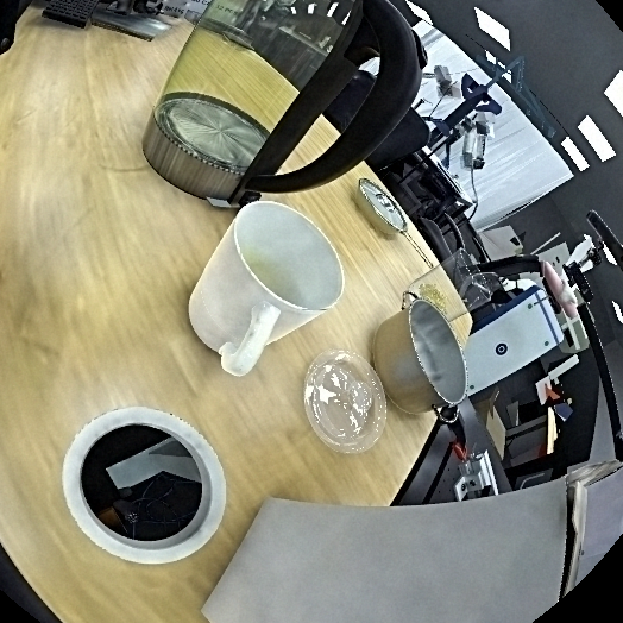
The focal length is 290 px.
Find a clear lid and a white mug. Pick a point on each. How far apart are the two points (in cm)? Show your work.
Clear lid: pixel (354, 420), depth ≈ 21.3 cm
White mug: pixel (279, 293), depth ≈ 21.4 cm
Gap across the image ≈ 12.1 cm
Depth gap = 21.4 - 21.3 = 0.1 cm
Distance = √(gap across the image² + depth gap²) = √(12.1² + 0.1²) = 12.1 cm
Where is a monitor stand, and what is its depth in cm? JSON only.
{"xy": [150, 30], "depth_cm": 41.6}
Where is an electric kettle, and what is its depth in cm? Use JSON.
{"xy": [297, 41], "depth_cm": 14.7}
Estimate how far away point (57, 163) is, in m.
0.176
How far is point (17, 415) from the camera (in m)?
0.092
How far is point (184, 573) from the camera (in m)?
0.094
